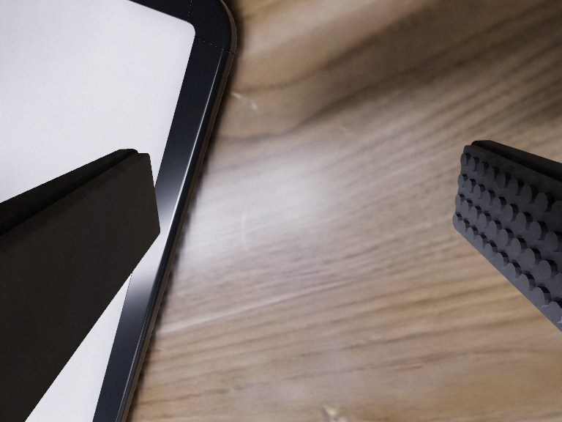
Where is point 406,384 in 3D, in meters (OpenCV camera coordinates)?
(0.059, 0.081, 0.187)

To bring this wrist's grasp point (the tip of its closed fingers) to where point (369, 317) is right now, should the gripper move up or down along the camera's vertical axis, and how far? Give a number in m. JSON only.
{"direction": "down", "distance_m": 0.058}

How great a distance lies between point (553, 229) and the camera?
6.1 centimetres

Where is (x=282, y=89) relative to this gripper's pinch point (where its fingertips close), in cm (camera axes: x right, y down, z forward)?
(-0.5, -4.2, 6.1)

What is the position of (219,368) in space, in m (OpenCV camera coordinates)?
(-0.032, 0.081, 0.205)

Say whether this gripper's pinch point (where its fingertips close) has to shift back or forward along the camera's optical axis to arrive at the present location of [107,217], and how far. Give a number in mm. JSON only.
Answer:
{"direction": "back", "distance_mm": 36}

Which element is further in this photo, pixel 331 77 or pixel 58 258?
pixel 331 77

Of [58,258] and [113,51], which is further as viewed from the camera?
[113,51]

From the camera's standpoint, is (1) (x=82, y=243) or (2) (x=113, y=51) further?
(2) (x=113, y=51)

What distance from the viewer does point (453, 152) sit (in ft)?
0.52

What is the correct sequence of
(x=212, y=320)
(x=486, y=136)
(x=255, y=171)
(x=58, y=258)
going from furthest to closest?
1. (x=212, y=320)
2. (x=255, y=171)
3. (x=486, y=136)
4. (x=58, y=258)

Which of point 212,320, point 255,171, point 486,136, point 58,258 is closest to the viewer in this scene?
point 58,258

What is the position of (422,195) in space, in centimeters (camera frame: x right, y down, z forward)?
(5.9, -0.7, 16.5)

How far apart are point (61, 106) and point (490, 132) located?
0.602 ft

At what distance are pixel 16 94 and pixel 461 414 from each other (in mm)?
254

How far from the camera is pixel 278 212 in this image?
0.18 meters

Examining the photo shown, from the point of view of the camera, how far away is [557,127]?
15.0cm

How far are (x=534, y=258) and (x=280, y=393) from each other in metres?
0.17

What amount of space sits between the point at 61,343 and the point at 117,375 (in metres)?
0.17

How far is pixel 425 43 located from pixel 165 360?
0.19 meters

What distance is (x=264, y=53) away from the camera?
0.16 m

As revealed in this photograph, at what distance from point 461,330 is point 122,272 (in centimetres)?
15.5

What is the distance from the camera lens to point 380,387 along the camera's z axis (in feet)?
0.62

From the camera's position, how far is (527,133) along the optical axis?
0.15m

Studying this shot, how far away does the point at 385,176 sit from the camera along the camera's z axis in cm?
16.6

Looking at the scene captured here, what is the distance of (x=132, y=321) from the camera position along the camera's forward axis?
193mm

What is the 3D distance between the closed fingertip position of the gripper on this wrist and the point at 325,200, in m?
0.07
